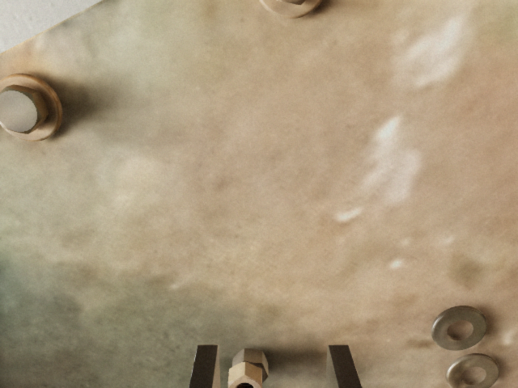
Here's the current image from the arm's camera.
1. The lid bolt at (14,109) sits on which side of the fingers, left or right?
left
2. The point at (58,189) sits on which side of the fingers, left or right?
left
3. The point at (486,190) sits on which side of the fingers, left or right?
right
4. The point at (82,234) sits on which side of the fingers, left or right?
left
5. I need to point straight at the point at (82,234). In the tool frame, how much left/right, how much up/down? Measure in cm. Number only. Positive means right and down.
[-7.5, -3.1]
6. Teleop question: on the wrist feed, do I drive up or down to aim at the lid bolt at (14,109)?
up
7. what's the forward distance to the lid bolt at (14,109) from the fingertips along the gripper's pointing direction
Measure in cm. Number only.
2.7
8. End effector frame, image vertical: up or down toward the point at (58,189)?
up
